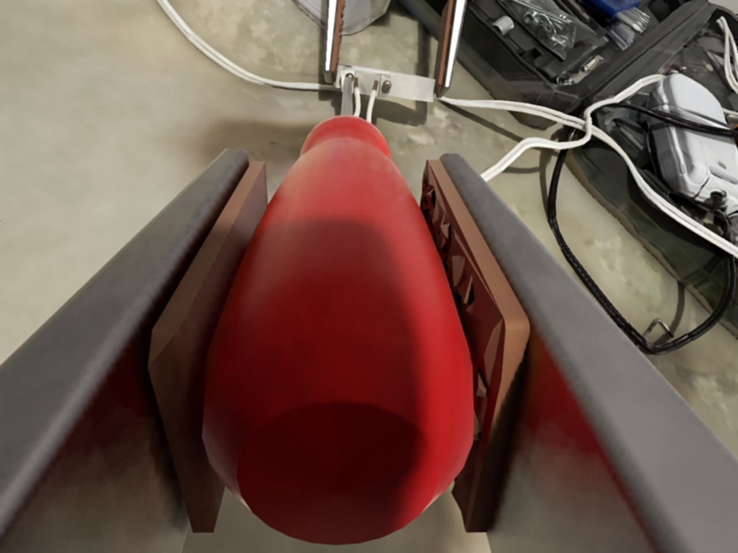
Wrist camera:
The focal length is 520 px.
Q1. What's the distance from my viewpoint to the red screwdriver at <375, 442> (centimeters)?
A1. About 3.6cm.

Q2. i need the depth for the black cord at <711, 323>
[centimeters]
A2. About 31.6cm.

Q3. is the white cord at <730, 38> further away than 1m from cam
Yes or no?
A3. No.

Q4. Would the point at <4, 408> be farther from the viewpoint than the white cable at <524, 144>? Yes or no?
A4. No.

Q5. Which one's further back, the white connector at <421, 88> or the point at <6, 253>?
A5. The white connector at <421, 88>.

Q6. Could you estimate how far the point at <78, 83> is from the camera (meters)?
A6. About 0.270m.

